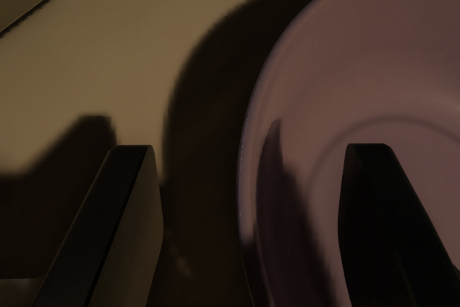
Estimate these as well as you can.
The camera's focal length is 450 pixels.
what sideways move puts the gripper in line with the spot at pixel 70,28 in metres? Format: JSON Positive means left.
=> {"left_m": 0.048}
Please estimate how far the spot at pixel 116,111 lies ahead of the gripper tips along its pointing axis. Measure in metres. Format: JSON
=> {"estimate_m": 0.038}
Tell me whether the spot at pixel 148,3 is left or right of the end effector. Format: JSON
=> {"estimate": "left"}
how far ahead along the gripper direction is the spot at pixel 70,28
Measure in metres. Format: JSON
=> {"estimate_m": 0.053}
How far left or right should I steer the arm to line up with the spot at pixel 116,111 in metres? Format: JSON Count left as positive.
=> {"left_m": 0.035}
What advance is still needed to bring the fingertips level with the spot at pixel 148,3 in metres? Format: JSON
=> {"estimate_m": 0.064}
